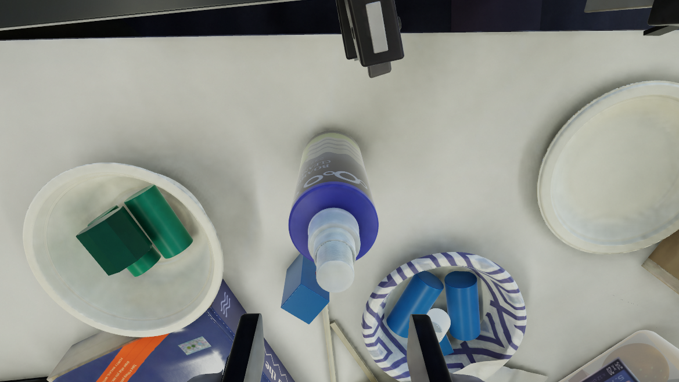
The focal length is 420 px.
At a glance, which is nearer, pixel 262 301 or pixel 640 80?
pixel 640 80

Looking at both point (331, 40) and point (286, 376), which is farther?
point (286, 376)

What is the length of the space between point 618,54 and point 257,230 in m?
0.334

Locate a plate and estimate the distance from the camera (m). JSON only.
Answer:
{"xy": [624, 135], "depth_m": 0.361}

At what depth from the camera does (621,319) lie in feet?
1.423

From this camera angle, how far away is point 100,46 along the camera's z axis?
0.328 metres

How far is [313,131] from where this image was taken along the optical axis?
35.7 centimetres

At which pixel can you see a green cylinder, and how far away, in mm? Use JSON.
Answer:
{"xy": [171, 235], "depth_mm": 357}

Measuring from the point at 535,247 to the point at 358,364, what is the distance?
0.700 feet

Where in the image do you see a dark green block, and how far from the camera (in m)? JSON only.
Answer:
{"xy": [114, 238], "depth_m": 0.319}

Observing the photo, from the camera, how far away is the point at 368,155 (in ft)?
1.199

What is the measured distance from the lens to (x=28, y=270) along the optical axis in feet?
1.310

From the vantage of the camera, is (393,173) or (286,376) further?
(286,376)

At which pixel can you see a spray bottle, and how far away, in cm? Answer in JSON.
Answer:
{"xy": [329, 189], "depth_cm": 22.8}

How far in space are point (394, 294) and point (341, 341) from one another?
81 millimetres

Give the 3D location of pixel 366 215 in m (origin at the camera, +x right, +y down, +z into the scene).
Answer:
(0.015, 0.014, 0.233)

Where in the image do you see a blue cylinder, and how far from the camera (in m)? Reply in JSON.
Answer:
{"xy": [463, 300], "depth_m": 0.383}

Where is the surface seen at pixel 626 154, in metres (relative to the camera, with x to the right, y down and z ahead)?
(0.245, -0.031, 0.368)

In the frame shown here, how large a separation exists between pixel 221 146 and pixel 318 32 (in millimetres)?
757

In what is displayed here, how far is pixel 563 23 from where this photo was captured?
1.037m

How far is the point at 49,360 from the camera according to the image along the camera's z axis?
43.9 centimetres

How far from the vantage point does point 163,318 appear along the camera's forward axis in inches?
14.12
